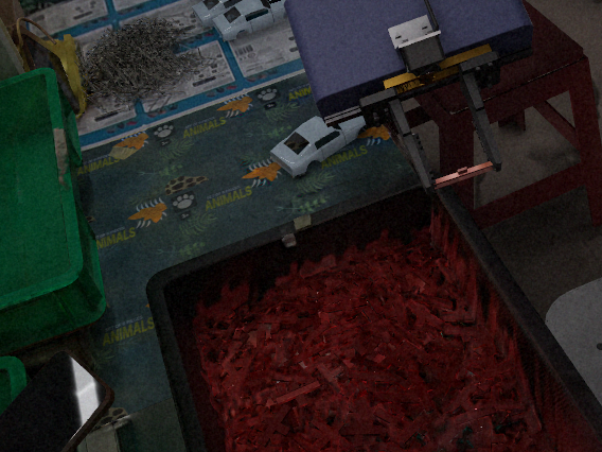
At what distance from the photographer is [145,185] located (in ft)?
3.47

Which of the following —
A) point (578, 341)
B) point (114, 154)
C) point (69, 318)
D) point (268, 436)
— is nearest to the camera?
point (268, 436)

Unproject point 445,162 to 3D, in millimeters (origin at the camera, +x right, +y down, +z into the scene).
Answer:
(266, -117, 1572)

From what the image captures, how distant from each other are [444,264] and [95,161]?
50.2cm

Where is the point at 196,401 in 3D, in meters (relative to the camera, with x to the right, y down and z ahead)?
(-0.091, 0.152, 0.740)

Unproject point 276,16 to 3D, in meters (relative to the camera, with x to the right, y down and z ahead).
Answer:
(-0.037, -0.308, 1.228)

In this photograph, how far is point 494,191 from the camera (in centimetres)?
191.1

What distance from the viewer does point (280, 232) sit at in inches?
33.00

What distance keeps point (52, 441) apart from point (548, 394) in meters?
0.39

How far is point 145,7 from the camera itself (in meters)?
1.33

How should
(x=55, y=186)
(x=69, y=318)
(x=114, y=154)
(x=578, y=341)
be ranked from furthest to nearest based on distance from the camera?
1. (x=578, y=341)
2. (x=114, y=154)
3. (x=55, y=186)
4. (x=69, y=318)

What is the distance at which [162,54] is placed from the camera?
121.9 centimetres

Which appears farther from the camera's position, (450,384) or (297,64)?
(297,64)

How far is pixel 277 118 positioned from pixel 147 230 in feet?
0.75

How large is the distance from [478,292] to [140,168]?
48.8 cm

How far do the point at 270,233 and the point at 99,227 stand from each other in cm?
28.5

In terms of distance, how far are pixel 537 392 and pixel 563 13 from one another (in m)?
1.77

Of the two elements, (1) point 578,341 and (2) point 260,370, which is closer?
(2) point 260,370

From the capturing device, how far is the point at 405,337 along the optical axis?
80.9 centimetres

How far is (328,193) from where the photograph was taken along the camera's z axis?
3.248 ft

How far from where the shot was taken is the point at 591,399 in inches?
26.31

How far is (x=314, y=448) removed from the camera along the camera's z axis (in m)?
0.76
